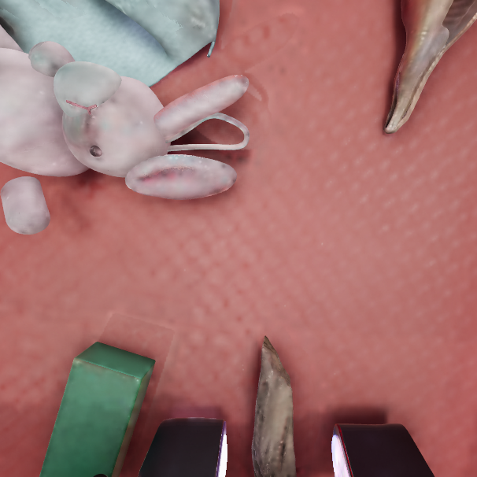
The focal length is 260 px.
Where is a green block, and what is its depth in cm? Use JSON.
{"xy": [115, 398], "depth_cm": 10.4}
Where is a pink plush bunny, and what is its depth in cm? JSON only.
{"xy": [19, 96], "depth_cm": 7.5}
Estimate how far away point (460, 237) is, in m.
0.115
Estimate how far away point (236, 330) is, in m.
0.117
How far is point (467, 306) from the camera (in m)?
0.118
